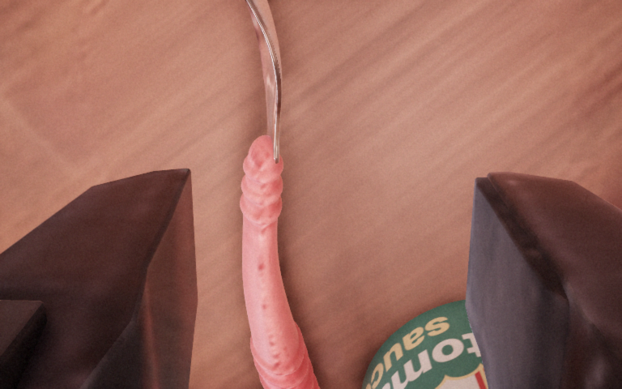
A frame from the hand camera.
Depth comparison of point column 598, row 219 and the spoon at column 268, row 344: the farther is the spoon at column 268, row 344.
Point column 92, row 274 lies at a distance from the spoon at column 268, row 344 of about 0.107 m.
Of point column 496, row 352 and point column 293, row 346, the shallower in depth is point column 496, row 352.
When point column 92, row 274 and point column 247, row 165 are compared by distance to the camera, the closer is point column 92, row 274.
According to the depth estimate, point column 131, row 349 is 0.061 m from the camera.
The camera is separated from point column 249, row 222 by 0.162 m.
